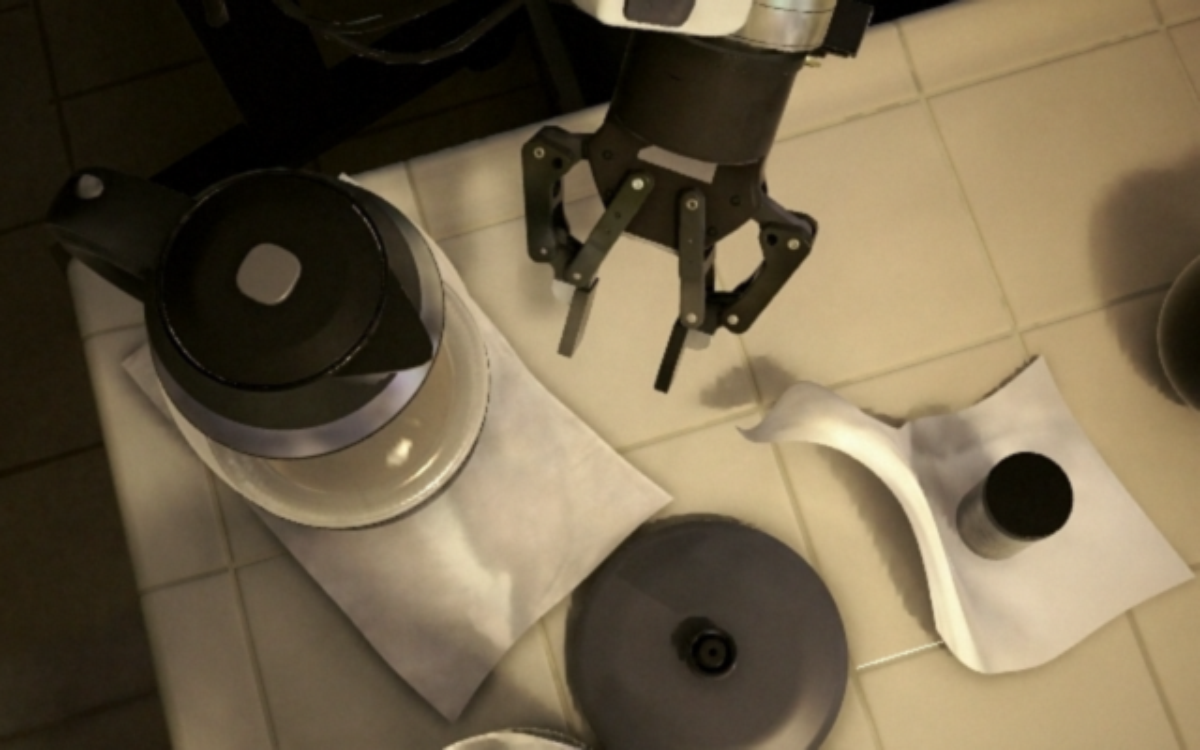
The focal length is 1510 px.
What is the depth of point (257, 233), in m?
0.647
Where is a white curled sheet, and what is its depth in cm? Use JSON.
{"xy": [1090, 585], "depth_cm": 81.9}
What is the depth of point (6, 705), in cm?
173.5
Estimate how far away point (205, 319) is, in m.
0.637
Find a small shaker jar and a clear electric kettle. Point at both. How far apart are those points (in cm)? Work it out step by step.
Small shaker jar: at (970, 533), depth: about 80.4 cm
Clear electric kettle: at (259, 284), depth: about 63.7 cm
Offset across the image: about 36.3 cm
Depth offset = 80.4 - 63.7 = 16.7 cm
Straight-line distance = sqrt(offset across the image^2 + depth offset^2) = sqrt(36.3^2 + 16.7^2) = 40.0 cm
